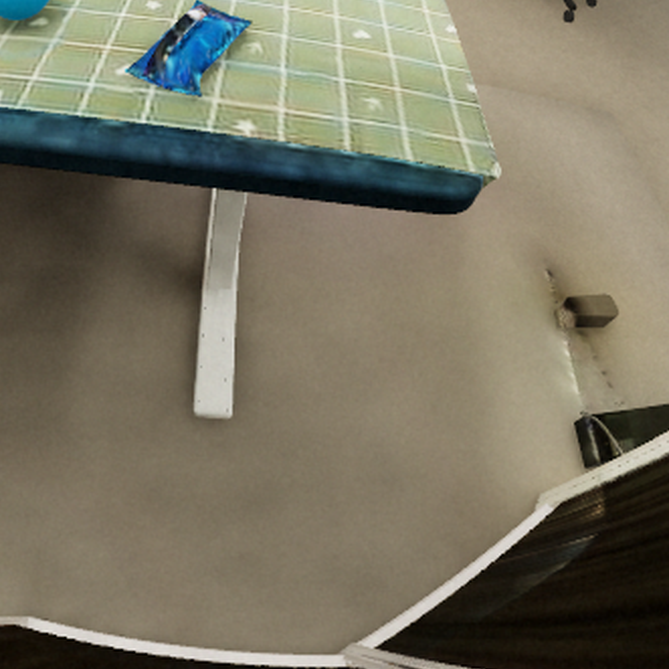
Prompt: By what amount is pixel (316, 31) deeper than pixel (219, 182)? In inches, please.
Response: 3 in

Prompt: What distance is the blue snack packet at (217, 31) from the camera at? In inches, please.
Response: 16 in

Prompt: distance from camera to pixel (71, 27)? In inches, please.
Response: 16 in

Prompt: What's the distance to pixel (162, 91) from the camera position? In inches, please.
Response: 15 in

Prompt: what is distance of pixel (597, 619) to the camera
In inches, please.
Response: 17 in

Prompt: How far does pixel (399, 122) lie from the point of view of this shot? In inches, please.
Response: 17 in

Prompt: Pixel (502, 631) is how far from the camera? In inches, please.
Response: 22 in

